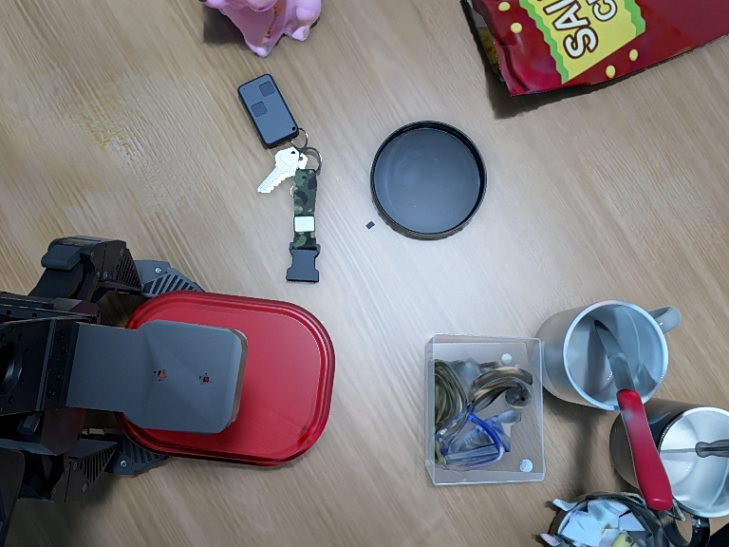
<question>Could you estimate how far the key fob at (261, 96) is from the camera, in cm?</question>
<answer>About 58.5cm.</answer>
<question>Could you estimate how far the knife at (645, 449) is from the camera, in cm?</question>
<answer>About 42.0cm.</answer>
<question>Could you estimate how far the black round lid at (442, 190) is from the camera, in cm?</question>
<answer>About 58.6cm.</answer>
